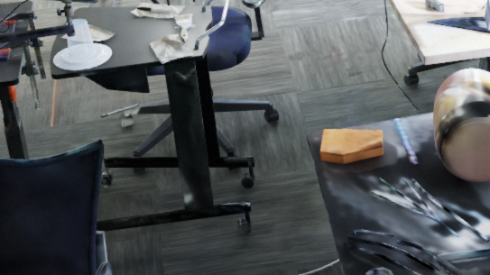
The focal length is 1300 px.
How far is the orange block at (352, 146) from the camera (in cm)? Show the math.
Physical size ≈ 17.8 cm
Edge pixels: (321, 146), (382, 146)
Size in the image = 382 - 321 = 61 px
Distance = focal length × physical size / size in the image = 1300 × 17.8 / 61 = 379.3 cm
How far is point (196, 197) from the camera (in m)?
4.406
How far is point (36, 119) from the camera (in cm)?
535.6
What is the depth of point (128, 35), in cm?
432.3
